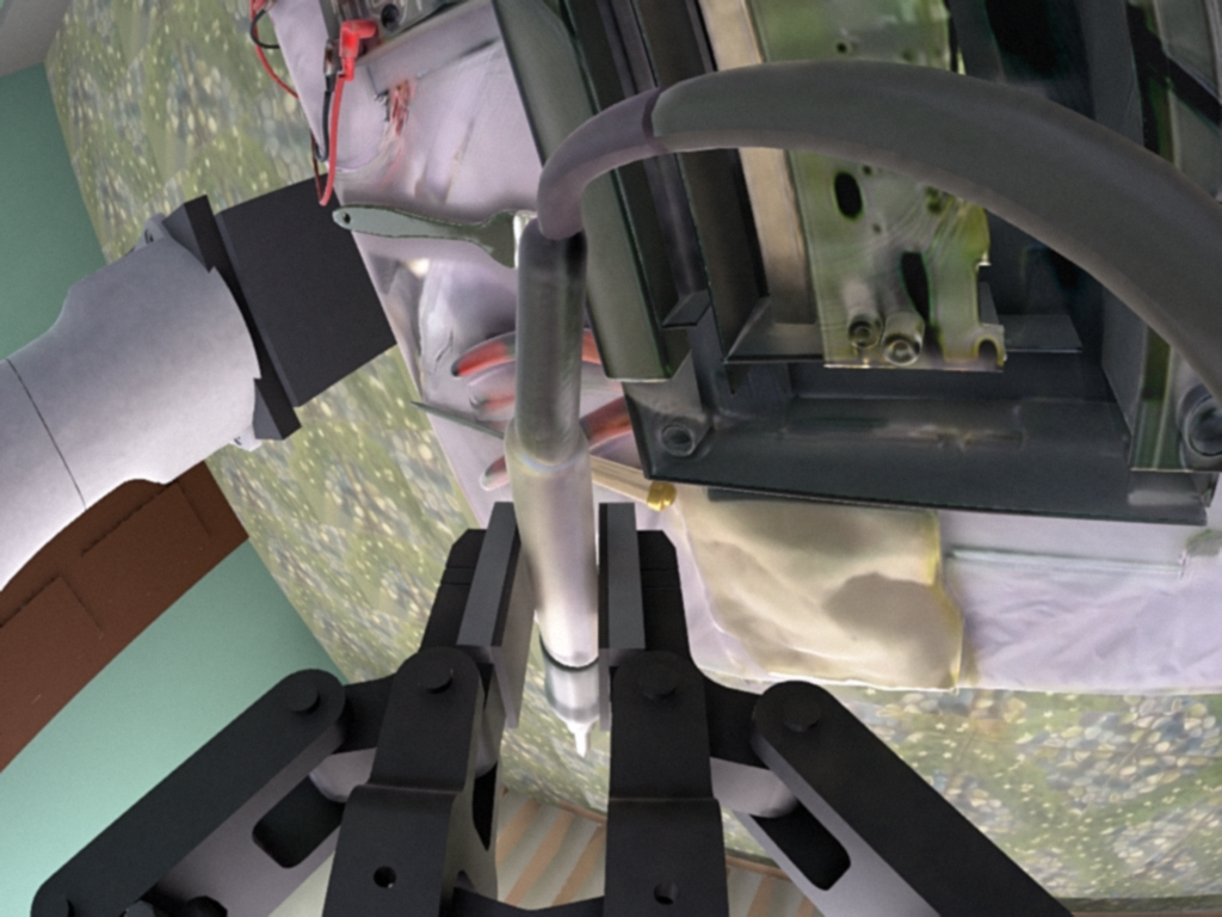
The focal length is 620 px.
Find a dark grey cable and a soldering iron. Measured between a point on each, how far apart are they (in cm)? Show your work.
Dark grey cable: pixel (888, 105), depth ≈ 1.6 cm
Soldering iron: pixel (549, 373), depth ≈ 6.9 cm
Offset in the image plane ≈ 1.6 cm
Depth offset = 6.9 − 1.6 = 5.3 cm
Total distance = √(offset in the image plane² + depth offset²) = √(1.6² + 5.3²) = 5.5 cm
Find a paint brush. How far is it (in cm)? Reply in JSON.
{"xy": [386, 215], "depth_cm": 23.8}
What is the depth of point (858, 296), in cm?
12.7
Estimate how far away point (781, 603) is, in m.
0.233
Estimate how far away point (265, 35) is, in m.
0.863
